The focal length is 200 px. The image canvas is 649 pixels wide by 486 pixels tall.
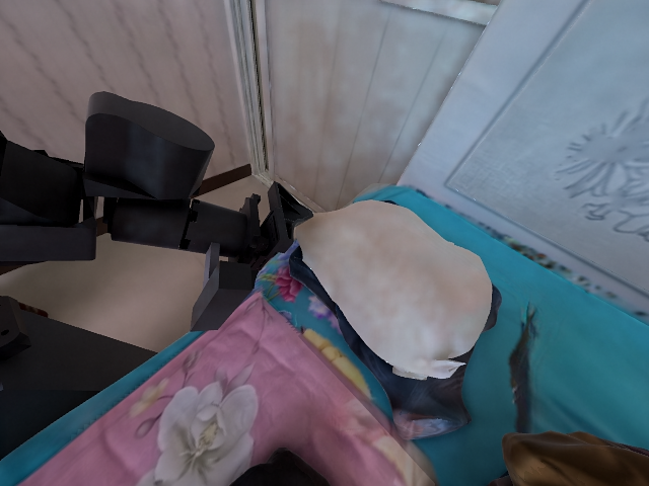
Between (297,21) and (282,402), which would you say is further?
(297,21)

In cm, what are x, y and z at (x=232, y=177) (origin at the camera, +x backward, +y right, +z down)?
(-116.7, -54.8, -39.1)

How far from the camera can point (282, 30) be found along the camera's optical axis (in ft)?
2.22

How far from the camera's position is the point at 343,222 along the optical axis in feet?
0.94

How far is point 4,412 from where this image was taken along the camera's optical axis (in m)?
0.21

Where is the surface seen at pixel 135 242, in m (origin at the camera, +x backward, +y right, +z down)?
(-0.177, -0.171, 0.000)

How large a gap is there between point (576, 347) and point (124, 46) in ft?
4.36

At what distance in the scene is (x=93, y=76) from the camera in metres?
0.60

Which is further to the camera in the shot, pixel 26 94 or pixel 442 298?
pixel 26 94

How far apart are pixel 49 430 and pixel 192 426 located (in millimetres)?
164

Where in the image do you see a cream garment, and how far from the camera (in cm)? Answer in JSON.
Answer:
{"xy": [383, 252], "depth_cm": 24.3}

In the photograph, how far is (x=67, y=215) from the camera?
0.446 feet

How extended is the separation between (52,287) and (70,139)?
0.53 meters

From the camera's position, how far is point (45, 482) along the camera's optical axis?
6.86 inches

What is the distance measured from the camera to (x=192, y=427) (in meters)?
0.20

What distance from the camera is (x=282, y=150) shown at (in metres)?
1.01

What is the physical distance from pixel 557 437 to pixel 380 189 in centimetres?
48.7

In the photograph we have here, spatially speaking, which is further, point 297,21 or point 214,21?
point 214,21
